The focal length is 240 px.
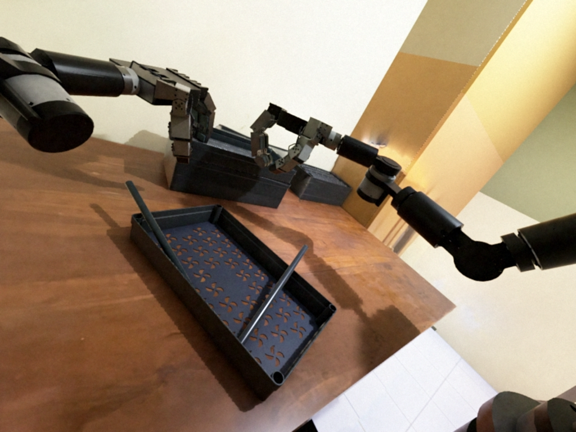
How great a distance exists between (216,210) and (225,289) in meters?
0.204

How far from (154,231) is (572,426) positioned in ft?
1.578

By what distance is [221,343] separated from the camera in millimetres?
319

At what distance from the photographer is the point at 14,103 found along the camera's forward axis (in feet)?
0.741

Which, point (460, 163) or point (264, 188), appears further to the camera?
point (460, 163)

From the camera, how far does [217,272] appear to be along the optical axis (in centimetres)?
44.0

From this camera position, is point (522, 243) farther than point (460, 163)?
No

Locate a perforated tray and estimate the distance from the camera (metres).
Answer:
(226, 279), 0.435 metres

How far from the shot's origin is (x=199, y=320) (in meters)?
0.338

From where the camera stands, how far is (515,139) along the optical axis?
4.687ft

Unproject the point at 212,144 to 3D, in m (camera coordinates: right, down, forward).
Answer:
(-0.227, -0.215, 0.709)

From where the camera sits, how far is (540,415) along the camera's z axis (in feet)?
0.490

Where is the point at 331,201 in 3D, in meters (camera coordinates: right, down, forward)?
(0.209, -0.069, 1.130)

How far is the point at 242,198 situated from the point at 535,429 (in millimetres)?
668

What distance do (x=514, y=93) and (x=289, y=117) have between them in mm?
1178

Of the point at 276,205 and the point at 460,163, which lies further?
the point at 460,163

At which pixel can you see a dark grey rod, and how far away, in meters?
[255,322], 0.358 meters

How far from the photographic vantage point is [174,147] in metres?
0.477

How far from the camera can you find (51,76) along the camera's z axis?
0.264 metres
